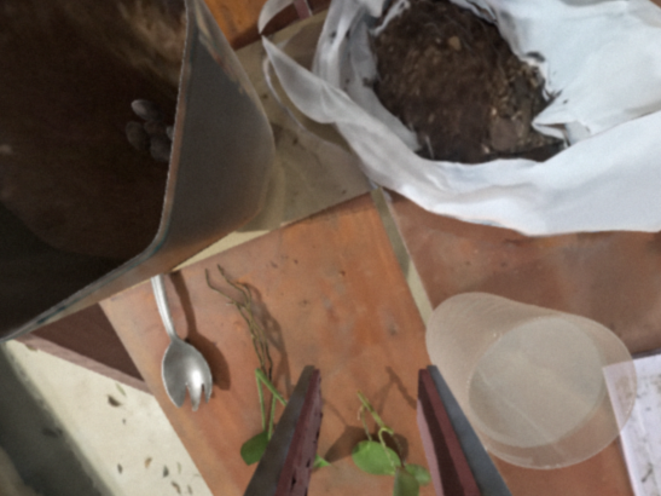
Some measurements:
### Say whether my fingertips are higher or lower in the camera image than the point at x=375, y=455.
Higher.

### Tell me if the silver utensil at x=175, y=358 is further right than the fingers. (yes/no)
No.

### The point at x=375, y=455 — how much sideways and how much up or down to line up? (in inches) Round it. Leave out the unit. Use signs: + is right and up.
0, -7

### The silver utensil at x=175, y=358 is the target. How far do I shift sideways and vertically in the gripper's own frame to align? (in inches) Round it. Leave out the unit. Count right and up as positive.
-7, -3

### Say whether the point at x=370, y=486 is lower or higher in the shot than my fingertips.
Lower.

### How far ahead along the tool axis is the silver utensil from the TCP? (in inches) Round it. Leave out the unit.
6

